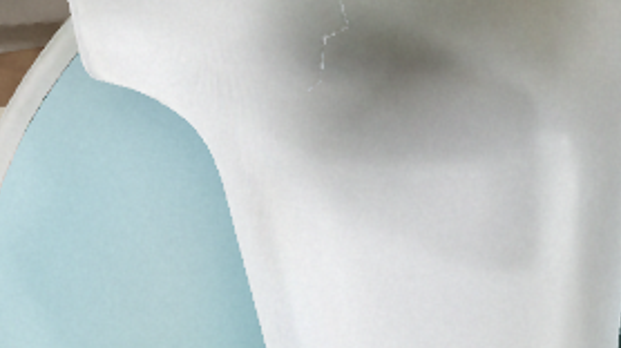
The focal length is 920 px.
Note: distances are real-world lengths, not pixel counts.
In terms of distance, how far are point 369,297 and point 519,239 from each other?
0.02 meters

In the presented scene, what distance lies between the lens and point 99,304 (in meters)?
0.13

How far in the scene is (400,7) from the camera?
88mm

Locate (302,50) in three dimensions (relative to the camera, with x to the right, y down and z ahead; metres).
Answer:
(-0.001, -0.012, 0.091)

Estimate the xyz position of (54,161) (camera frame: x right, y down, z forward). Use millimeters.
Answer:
(-35, -1, 131)

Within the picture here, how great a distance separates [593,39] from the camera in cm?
8.9

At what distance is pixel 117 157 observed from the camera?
130 mm

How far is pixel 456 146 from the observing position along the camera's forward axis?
0.09 m

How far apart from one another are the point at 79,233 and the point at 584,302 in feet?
0.24

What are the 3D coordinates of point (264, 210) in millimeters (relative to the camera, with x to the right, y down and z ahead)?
(-5, 4, 96)

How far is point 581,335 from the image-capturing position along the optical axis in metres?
0.10

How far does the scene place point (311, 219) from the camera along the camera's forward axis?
9.3cm

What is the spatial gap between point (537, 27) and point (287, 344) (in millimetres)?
43

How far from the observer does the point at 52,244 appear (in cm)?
13.3

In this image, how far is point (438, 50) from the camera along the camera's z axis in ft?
0.29

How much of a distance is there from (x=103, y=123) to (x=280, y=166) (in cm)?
4.5
